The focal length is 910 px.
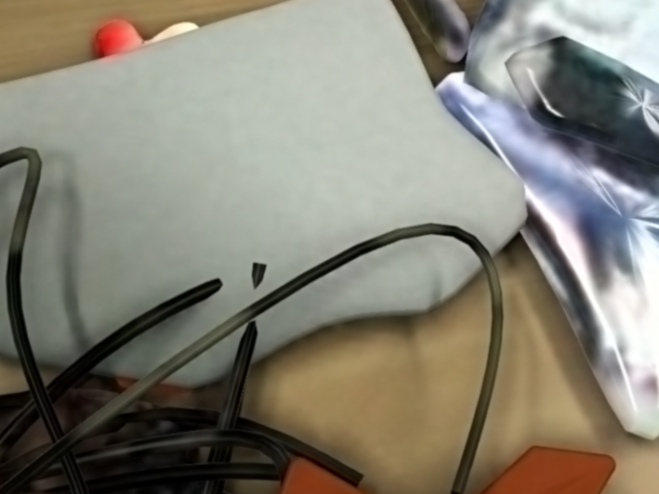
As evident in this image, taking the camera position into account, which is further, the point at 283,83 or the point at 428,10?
the point at 428,10

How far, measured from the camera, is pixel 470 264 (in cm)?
31.7

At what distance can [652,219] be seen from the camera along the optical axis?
32.1cm

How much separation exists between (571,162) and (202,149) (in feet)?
0.436

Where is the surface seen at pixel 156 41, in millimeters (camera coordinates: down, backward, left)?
(-77, -349, 64)

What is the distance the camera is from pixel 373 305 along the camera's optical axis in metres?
0.308

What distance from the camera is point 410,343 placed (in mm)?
320

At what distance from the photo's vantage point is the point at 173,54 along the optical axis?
1.116 ft

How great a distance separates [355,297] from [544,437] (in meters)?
0.082

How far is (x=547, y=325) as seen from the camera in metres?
0.325

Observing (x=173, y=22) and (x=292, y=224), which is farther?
(x=173, y=22)

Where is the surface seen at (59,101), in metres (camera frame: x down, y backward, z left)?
(-0.050, -0.326, 0.092)

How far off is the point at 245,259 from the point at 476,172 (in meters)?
0.088

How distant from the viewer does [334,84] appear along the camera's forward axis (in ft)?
1.110

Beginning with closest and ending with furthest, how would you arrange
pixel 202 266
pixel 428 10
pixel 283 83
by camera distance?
pixel 202 266 → pixel 283 83 → pixel 428 10

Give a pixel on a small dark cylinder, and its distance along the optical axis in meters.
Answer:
(438, 18), 0.357 meters

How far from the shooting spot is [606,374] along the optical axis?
30.6 cm

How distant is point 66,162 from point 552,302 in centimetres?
17.7
